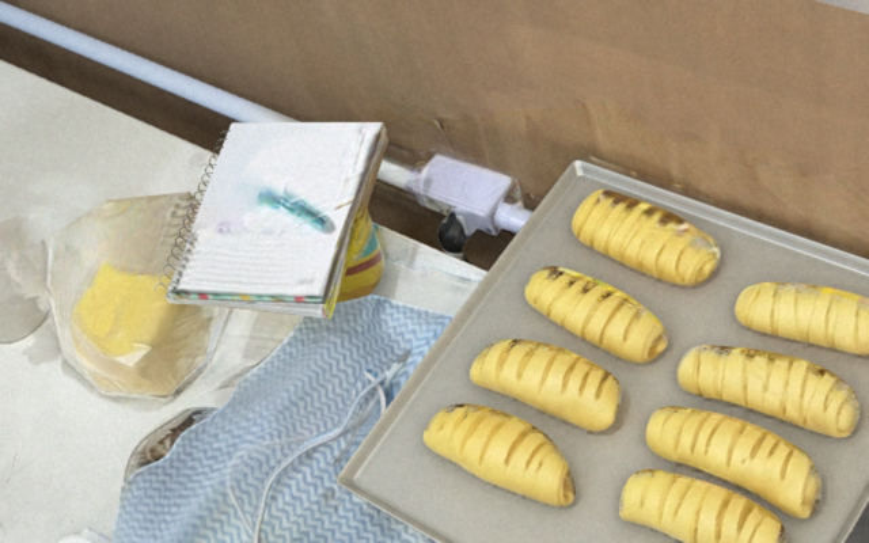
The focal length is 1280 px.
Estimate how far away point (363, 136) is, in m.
1.216
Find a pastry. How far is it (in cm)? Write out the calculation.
Location: (580, 397)
Edge pixels: (537, 408), (561, 347)
Apparent span = sqrt((561 - 537)^2 + (408 - 347)^2) = 66 px
Real span ≈ 5.3 cm
Depth = focal length * real span / apparent span = 1280 * 5.3 / 66 = 102.8 cm
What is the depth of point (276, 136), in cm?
124.8
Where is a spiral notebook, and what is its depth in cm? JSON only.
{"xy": [273, 216], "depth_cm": 118.5}
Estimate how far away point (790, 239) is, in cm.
107.9
